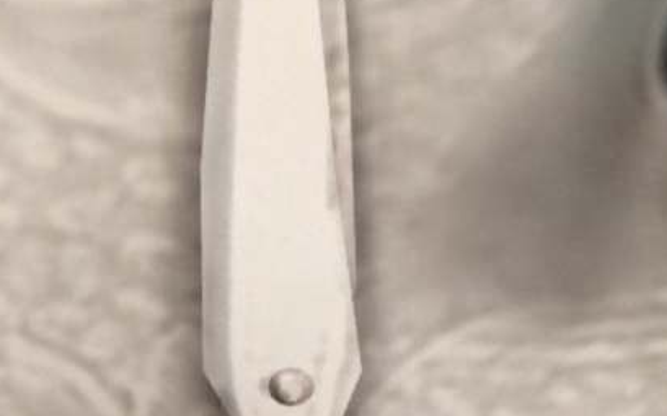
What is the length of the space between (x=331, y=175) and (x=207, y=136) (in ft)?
0.05

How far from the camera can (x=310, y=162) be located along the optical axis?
105 mm

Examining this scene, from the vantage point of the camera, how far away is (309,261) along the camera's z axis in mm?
110

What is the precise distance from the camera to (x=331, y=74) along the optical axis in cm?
10.2

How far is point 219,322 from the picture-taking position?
0.370ft

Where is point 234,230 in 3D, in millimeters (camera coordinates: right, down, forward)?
(-11, 3, 108)

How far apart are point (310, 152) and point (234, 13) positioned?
0.055 feet

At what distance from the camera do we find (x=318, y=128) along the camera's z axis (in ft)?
0.34

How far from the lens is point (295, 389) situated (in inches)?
4.56

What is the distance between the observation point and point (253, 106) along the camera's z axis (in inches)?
4.02

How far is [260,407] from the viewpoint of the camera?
0.386ft

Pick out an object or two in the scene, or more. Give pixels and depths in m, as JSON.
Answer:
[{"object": "scissors", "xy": [292, 193], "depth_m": 0.106}]

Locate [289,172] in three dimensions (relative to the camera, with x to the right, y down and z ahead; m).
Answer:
(-0.005, -0.004, 0.105)
